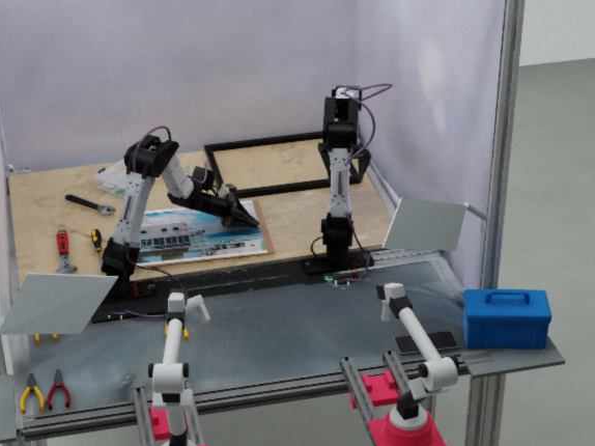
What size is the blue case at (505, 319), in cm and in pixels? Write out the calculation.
Real size ≈ 21.5 cm
Edges: (463, 319), (551, 319)
Size in the image = 551 − 463 = 88 px
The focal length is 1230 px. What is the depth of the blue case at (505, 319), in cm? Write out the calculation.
Distance = focal length × real size / size in the image = 1230 × 21.5 / 88 = 300.5 cm
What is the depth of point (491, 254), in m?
3.173
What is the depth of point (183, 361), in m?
3.074
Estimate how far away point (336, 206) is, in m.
3.334
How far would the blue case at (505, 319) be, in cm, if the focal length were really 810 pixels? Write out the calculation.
Distance = focal length × real size / size in the image = 810 × 21.5 / 88 = 197.9 cm
